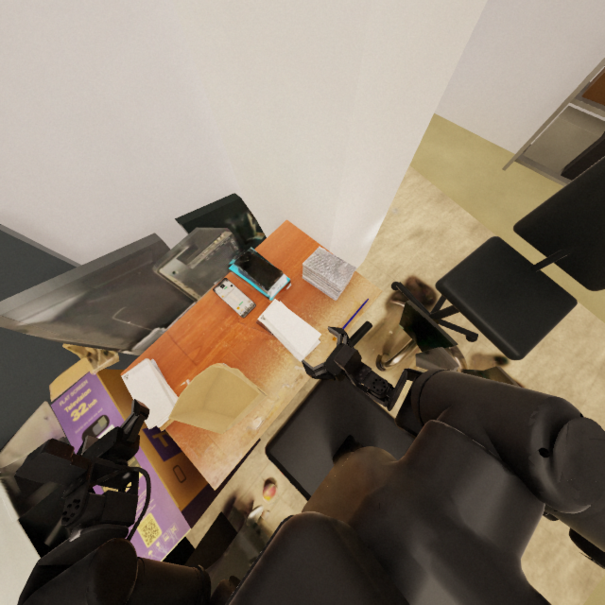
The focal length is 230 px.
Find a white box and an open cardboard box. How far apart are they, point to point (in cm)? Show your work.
White box: at (275, 318), depth ~ 71.0 cm
Open cardboard box: at (226, 387), depth ~ 71.2 cm
Gap across the image ~ 26.2 cm
Depth gap = 71.2 - 71.0 = 0.2 cm
Distance = sqrt(gap across the image**2 + depth gap**2) = sqrt(26.2**2 + 0.2**2) = 26.2 cm
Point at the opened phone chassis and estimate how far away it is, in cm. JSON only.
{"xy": [229, 297], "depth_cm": 80.4}
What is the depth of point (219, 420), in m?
0.631
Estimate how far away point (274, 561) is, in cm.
12.3
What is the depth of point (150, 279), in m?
0.628
